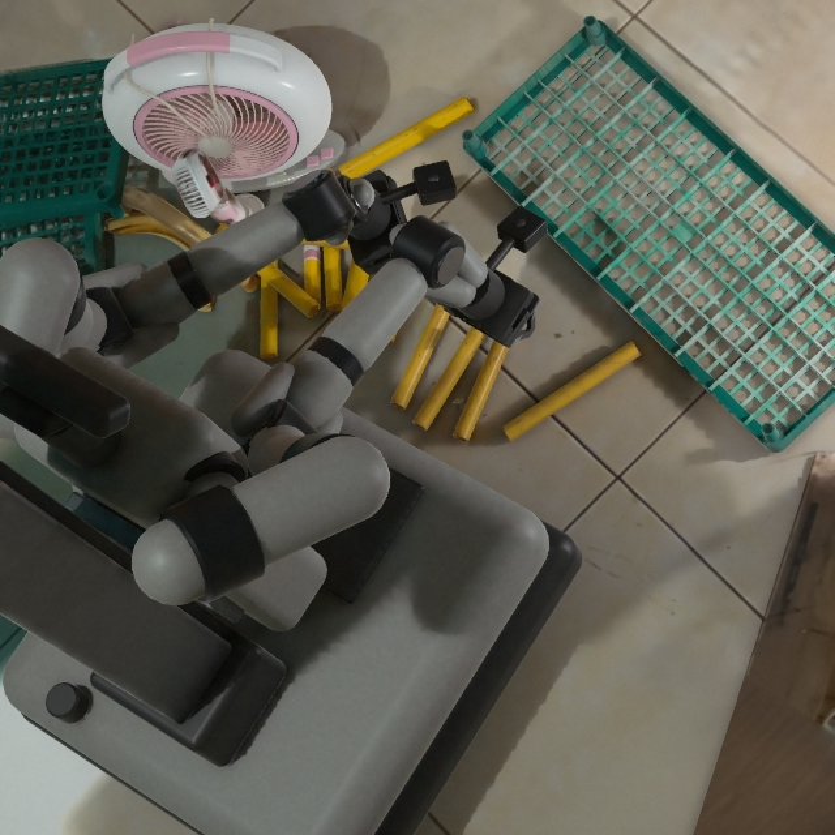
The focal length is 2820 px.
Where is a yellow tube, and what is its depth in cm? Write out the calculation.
Position in the image: (562, 399)
Edge pixels: (506, 434), (636, 347)
Size in the image = √((636 - 506)² + (434 - 347)²) = 156 px
True size ≈ 17.8 cm
Depth = focal length × true size / size in the image = 2820 × 17.8 / 156 = 321.8 cm
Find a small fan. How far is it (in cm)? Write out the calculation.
Position in the image: (200, 185)
Edge pixels: (193, 215), (221, 181)
Size in the image = √((221 - 193)² + (215 - 181)²) = 44 px
True size ≈ 5.3 cm
Depth = focal length × true size / size in the image = 2820 × 5.3 / 44 = 339.7 cm
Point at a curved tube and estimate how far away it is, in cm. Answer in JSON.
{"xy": [159, 206], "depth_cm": 337.5}
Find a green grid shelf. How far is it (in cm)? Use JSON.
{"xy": [33, 209], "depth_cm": 344.0}
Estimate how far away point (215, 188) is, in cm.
334.1
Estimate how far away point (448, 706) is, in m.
2.976
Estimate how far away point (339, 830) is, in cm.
293.1
